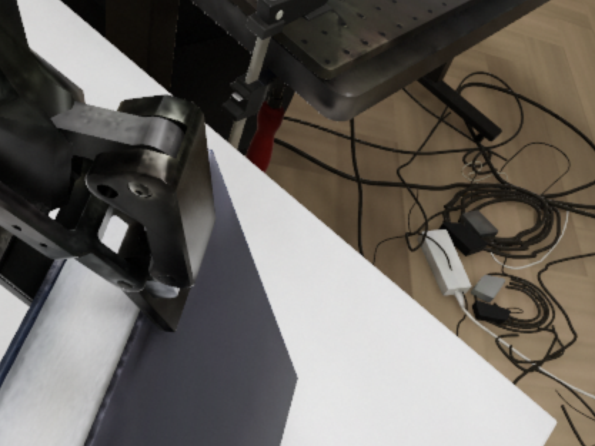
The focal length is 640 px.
Looking from the camera, how much further away is the spot at (294, 153) than the spot at (270, 285) (cm)? Return JSON.
=> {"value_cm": 117}
Estimate the camera's range to the spot at (507, 178). In cm, please. Return JSON.
=> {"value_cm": 188}
Along the viewing direction, how far away is the white rectangular block seen at (440, 265) (cm)? Return JSON.
=> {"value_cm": 157}
